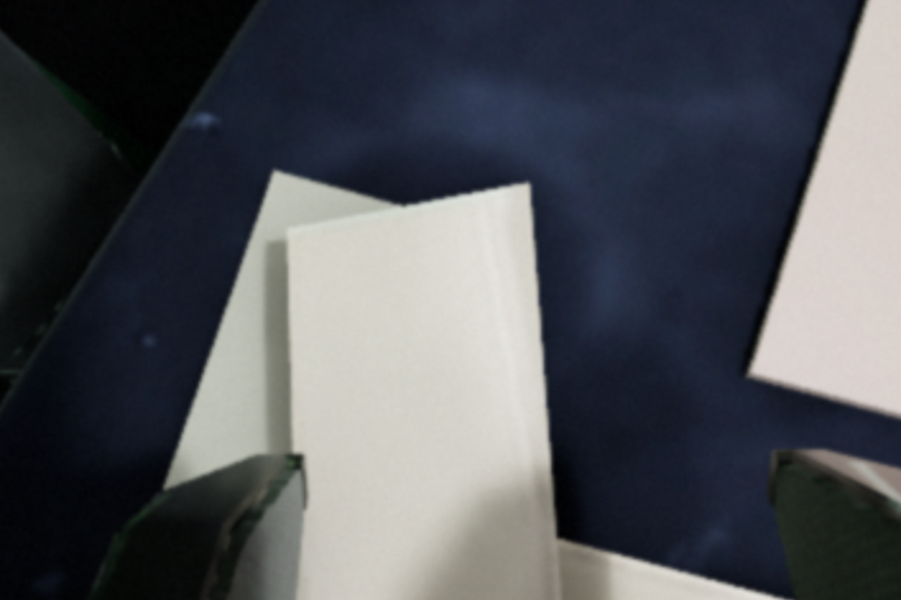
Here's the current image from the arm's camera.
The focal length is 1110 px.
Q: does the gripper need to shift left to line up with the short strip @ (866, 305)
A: no
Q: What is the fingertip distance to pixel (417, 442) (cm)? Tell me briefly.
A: Pixel (417, 442) lies roughly 3.2cm from the fingertips.
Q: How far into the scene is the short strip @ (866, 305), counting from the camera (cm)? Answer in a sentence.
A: From the viewpoint of this photo, the short strip @ (866, 305) is 15.0cm away.
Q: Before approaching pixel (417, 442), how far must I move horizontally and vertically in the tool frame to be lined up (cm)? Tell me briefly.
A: Move 1.4cm to the left and 1.1cm down.
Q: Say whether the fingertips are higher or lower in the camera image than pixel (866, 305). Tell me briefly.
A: In the camera image, the fingertips appear lower than pixel (866, 305).
